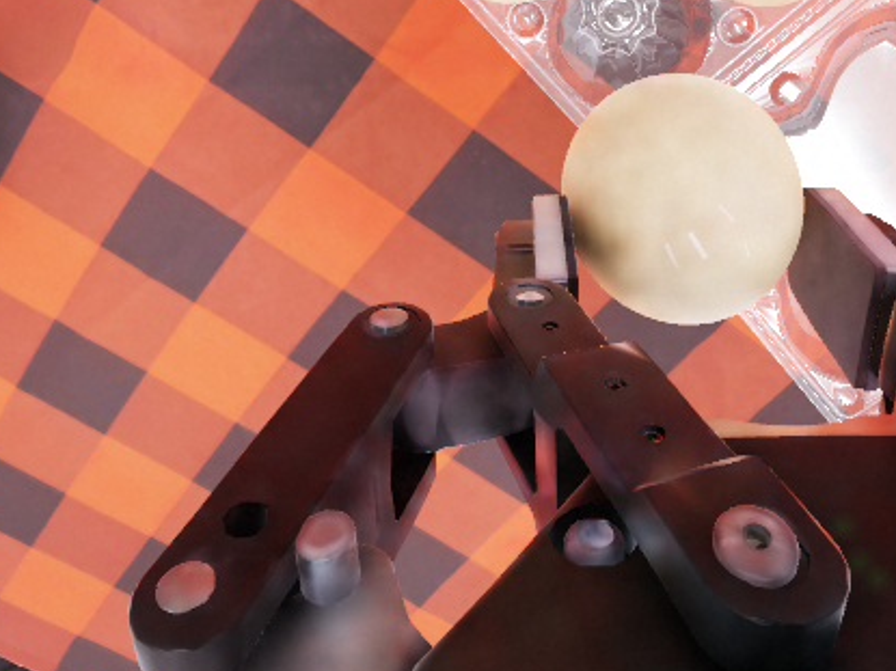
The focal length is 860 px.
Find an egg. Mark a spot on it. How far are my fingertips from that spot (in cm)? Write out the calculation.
Where the fingertips would meet: at (675, 234), depth ≈ 17.0 cm
Egg: at (717, 231), depth ≈ 13.5 cm
Forward = object depth − fingertip depth = 13.5 − 17.0 = -3.5 cm
Right of the fingertips ≈ -0.1 cm
Down from the fingertips ≈ 0.0 cm
Total distance = √(forward² + right² + down²) = √((-3.5)² + (-0.1)² + 0.0²) = 3.5 cm
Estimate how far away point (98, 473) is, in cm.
37.0
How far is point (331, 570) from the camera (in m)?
0.081
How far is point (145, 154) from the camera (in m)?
0.302
